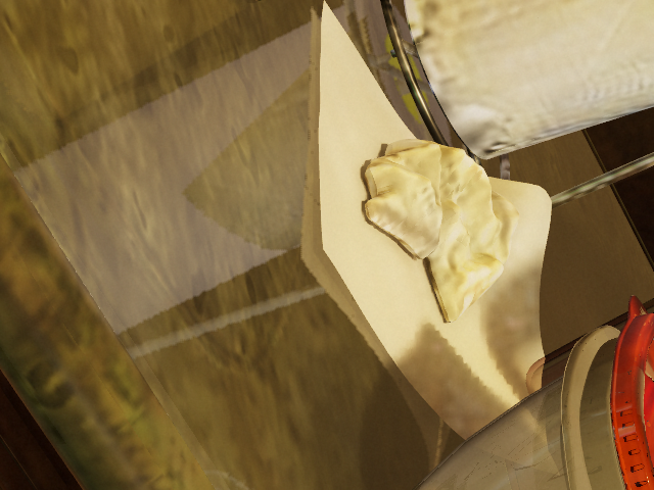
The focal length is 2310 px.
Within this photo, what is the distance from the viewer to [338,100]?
86.9 centimetres

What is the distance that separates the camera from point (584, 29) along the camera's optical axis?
3.099 feet

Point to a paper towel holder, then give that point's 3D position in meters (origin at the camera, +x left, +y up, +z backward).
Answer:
(402, 46), at (-0.031, 0.082, -0.950)

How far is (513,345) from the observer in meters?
0.926

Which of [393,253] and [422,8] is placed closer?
[393,253]

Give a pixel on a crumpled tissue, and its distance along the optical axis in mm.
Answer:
(446, 211), 891 mm

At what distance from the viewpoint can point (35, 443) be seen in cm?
66.3

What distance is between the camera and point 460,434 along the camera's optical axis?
843 millimetres

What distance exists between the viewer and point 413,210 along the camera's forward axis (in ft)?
2.830

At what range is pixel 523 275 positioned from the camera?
0.935 m

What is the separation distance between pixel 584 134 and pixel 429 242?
16.06 inches

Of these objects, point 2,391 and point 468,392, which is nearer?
point 2,391

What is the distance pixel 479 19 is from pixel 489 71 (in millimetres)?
22

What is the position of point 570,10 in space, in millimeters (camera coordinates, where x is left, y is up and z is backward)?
(-100, 96, -945)

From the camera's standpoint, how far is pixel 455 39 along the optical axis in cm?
96.3

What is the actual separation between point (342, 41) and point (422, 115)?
6.7cm

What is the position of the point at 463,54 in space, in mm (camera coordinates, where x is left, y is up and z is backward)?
(-57, 79, -962)

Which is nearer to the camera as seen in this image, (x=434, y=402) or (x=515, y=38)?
(x=434, y=402)

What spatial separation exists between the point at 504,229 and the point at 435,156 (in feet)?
0.195
